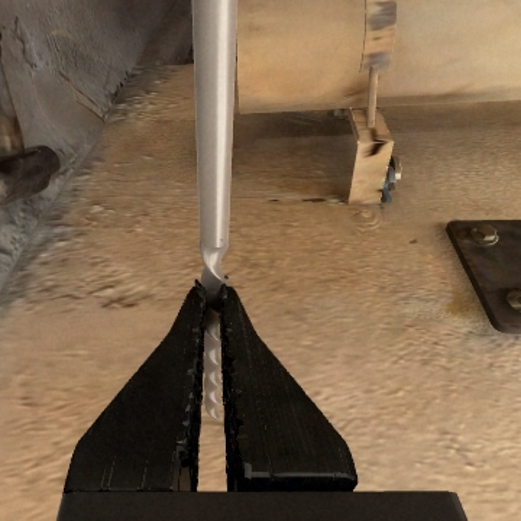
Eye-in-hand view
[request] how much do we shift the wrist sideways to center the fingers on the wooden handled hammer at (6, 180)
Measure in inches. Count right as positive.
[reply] -6.9
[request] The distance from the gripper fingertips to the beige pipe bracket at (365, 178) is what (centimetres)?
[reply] 27.3
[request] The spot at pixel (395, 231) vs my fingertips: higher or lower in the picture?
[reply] higher
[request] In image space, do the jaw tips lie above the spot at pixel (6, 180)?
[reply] no
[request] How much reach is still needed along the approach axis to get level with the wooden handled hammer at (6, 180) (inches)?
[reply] 7.4
